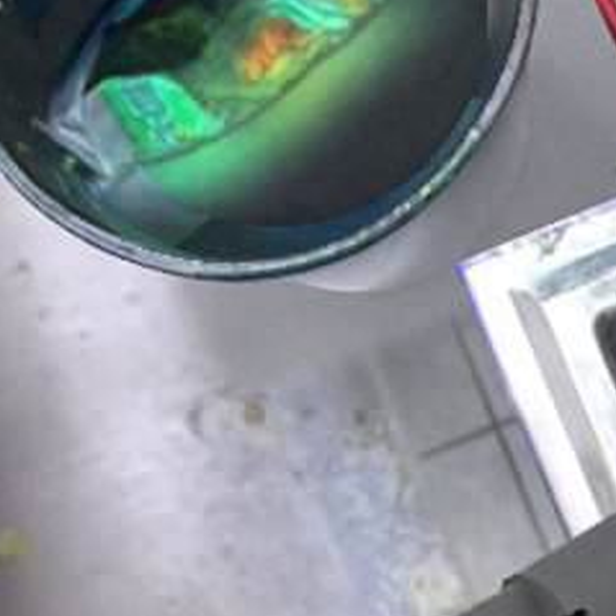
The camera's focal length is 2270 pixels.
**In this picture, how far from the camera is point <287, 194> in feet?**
around 6.4 feet

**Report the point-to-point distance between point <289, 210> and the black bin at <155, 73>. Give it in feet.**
around 0.6 feet

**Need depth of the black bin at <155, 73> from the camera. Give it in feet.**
around 6.5 feet

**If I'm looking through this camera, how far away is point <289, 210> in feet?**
around 6.4 feet

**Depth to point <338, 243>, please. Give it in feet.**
around 5.7 feet

